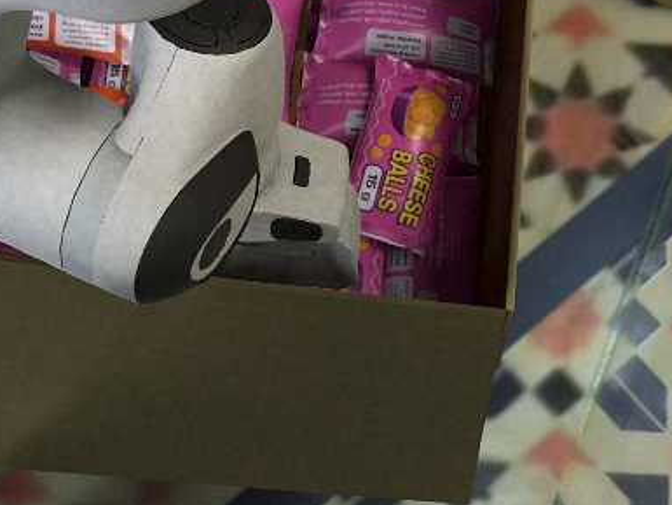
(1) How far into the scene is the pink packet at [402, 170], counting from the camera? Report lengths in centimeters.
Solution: 133.4
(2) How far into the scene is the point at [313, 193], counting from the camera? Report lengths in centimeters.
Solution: 115.4
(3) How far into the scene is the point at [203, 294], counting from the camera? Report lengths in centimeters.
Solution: 115.9
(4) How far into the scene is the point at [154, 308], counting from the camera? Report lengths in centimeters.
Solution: 116.6
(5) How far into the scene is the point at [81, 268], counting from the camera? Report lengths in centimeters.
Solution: 103.3
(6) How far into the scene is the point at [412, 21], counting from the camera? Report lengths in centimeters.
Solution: 139.3
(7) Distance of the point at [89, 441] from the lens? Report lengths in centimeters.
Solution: 122.1
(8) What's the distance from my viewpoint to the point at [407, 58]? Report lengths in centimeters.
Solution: 139.6
